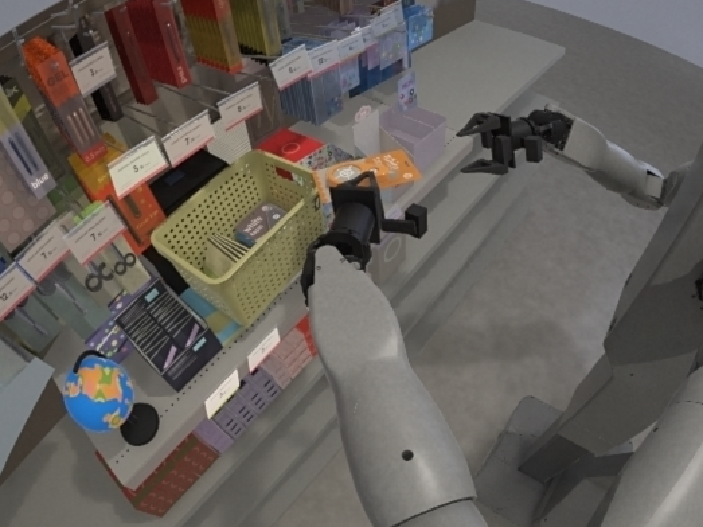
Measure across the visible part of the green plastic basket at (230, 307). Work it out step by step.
Physical size ≈ 26.3 cm
Opposite edges: (206, 184), (296, 274)
Size in pixels = √((296 - 206)² + (274 - 184)²) = 127 px
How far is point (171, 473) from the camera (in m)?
0.86
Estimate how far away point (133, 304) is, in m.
0.81
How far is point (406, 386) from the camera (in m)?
0.40
